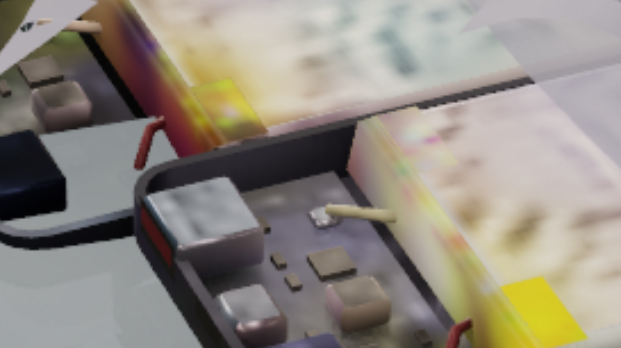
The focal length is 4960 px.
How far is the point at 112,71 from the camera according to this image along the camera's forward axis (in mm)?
700

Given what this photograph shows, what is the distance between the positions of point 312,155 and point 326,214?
0.013m

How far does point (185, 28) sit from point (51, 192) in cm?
3.8

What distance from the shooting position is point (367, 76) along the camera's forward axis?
0.679 metres

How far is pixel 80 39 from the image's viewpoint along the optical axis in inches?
27.59

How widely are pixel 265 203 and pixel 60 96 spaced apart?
0.040m

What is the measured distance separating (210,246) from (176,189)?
0.039 ft

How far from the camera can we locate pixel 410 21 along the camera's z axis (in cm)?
68.9

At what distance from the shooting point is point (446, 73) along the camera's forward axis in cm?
67.9

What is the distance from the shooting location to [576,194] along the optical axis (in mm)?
646

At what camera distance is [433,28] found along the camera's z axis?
2.257ft

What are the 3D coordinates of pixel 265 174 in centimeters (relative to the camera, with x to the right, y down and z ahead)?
(-0.6, 0.0, 66.3)

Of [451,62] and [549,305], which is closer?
[549,305]

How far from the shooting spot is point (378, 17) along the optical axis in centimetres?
69.0

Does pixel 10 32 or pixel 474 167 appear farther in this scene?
pixel 10 32

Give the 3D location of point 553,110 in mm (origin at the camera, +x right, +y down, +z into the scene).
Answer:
(32, -8, 661)

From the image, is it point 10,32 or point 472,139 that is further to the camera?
point 10,32

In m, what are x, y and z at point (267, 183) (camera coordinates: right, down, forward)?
(-0.006, 0.001, 0.664)

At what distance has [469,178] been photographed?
2.127ft

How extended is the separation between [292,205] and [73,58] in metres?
0.054

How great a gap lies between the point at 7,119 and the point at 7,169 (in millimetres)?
23
